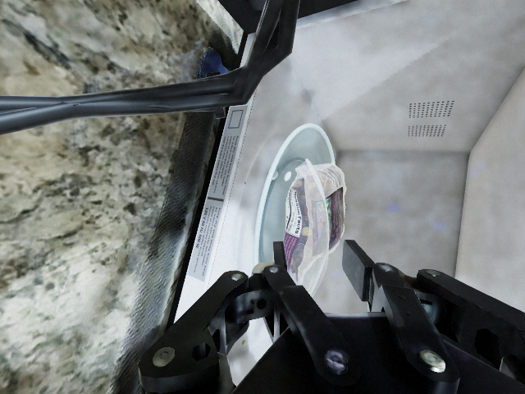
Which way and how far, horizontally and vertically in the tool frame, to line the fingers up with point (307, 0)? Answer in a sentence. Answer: You'd move 0.1cm right and 18.5cm up.
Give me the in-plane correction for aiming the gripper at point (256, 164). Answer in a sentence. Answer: You'd go 4.2cm left and 5.4cm up.
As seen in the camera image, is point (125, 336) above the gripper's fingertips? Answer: No.
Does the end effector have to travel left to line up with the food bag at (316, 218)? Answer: No
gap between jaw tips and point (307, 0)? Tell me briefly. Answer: 19.5cm away.
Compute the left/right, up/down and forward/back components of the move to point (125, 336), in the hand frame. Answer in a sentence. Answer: I'd say 15.0cm left, 8.5cm down and 1.8cm forward.
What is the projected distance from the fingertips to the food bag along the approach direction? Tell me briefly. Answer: Roughly 7.0cm ahead of the tips.
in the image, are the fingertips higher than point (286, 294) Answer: Yes.
